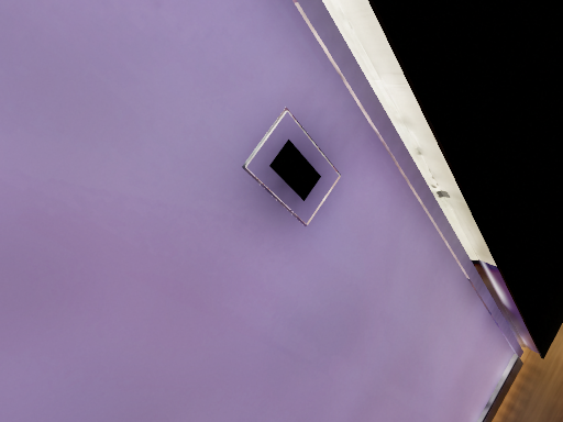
The distance from the camera to the framed black rectangle located at (294, 160) comes out to 434 millimeters.
The depth of the spot at pixel (552, 15) is 600 millimeters.
In camera coordinates, the spot at pixel (411, 48) has a depth of 423 millimeters.
Of the two, the spot at pixel (498, 219) and the spot at pixel (559, 201), the one nearest the camera is the spot at pixel (498, 219).
